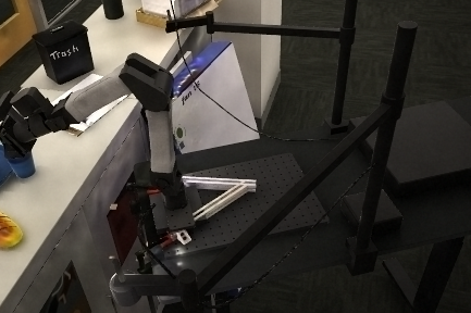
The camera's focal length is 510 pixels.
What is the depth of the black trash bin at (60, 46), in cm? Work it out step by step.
True size ≈ 19.6 cm
Opposite edges: (56, 25), (77, 77)
Apparent size = √((77 − 56)² + (77 − 25)²) = 56 px
Distance = focal length × true size ÷ apparent size = 510 × 19.6 ÷ 56 = 178.5 cm
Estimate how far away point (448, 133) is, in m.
1.529
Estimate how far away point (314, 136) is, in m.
1.668
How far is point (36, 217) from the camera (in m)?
1.347
